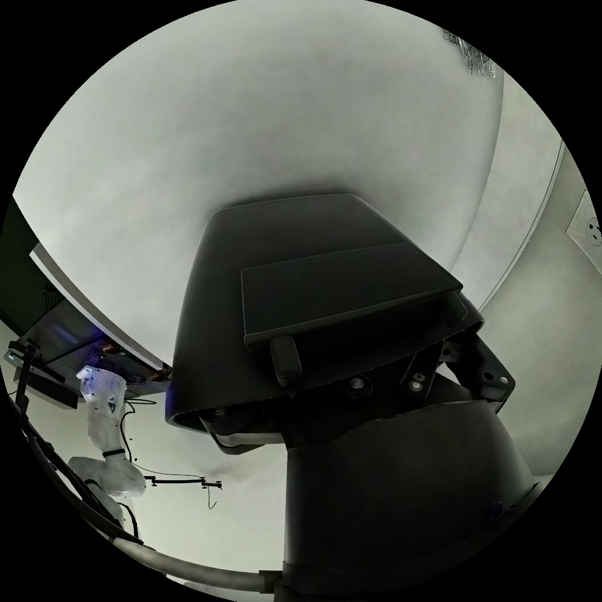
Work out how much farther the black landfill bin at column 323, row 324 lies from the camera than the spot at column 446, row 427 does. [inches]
1.2in
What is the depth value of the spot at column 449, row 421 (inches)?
1.2in
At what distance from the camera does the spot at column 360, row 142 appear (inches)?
5.9in
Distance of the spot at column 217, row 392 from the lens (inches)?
2.5in
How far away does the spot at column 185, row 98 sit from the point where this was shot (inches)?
3.4in
